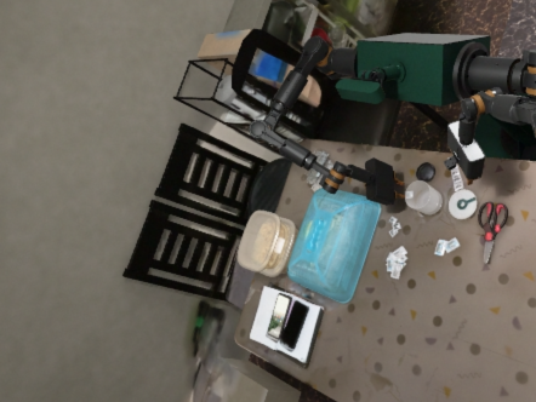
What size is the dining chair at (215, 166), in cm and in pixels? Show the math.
Actual size ≈ 37.5 cm
Edges: (200, 210), (225, 142)
Size in the image = √((225 − 200)² + (210 − 142)²) = 72 px
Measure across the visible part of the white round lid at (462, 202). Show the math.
Actual size ≈ 10.1 cm
Edges: (462, 188), (462, 219)
Size in the image = 219 − 188 = 31 px
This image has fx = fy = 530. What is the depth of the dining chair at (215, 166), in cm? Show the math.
Depth = focal length × actual size / size in the image = 530 × 37.5 / 72 = 276.0 cm
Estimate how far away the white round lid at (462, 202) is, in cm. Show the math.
Depth = focal length × actual size / size in the image = 530 × 10.1 / 31 = 172.7 cm
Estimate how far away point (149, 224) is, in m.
2.552
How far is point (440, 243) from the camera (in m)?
1.748
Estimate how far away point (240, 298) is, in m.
2.708
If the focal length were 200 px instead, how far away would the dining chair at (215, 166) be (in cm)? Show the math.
Depth = focal length × actual size / size in the image = 200 × 37.5 / 72 = 104.2 cm
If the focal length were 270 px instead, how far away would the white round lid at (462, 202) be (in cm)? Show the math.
Depth = focal length × actual size / size in the image = 270 × 10.1 / 31 = 88.0 cm
